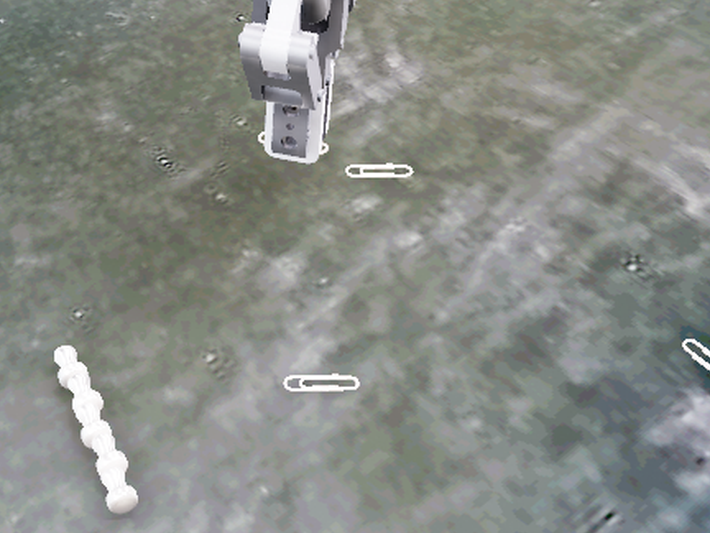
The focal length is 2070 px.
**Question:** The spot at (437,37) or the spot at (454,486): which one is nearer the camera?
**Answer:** The spot at (454,486).

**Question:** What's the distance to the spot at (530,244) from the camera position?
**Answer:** 855 millimetres.

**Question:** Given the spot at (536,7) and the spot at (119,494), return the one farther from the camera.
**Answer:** The spot at (536,7).

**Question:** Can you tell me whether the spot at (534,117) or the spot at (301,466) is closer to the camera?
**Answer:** The spot at (301,466).

